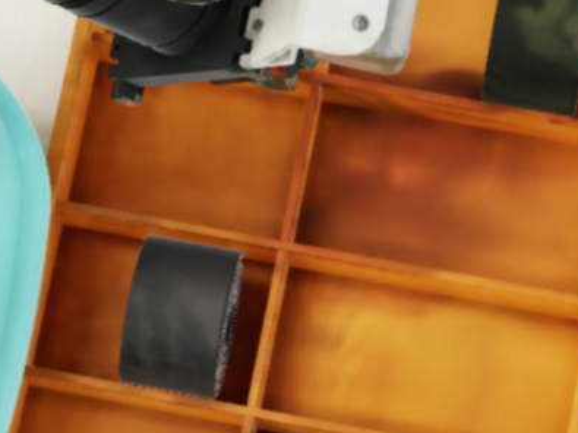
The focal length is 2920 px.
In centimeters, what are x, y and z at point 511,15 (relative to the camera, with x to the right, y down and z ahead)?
(9.6, -8.7, 126.3)

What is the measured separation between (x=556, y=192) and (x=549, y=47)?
0.261 feet

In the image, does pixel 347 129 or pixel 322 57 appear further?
pixel 347 129

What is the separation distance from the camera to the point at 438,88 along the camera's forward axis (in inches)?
52.06

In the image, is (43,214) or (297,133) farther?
(297,133)

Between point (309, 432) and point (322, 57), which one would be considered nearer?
point (322, 57)

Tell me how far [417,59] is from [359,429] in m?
0.180

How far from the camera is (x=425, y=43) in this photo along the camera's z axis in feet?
4.354

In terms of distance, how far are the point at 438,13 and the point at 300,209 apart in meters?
0.111

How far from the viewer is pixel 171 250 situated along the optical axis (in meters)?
1.255

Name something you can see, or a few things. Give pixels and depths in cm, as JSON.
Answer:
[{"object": "black roll", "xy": [177, 328], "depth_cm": 123.9}]

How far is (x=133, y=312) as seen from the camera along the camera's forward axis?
124.0cm

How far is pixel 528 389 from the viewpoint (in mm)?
1291

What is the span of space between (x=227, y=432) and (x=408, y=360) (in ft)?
0.284

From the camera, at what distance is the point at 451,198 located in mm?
1311

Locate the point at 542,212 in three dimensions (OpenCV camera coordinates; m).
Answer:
(0.114, -0.002, 1.308)

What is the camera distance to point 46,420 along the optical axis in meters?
1.295

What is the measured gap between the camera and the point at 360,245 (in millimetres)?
1308
